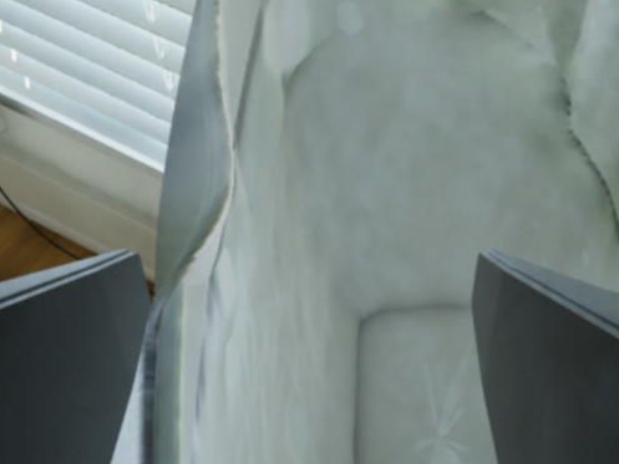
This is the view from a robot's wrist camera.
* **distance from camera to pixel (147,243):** 1293 millimeters.
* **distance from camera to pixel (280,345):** 375 millimeters.
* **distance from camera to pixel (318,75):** 383 millimeters.
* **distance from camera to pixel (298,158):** 398 millimeters.
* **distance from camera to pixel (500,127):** 421 millimeters.
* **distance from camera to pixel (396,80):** 398 millimeters.
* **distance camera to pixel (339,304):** 495 millimeters.
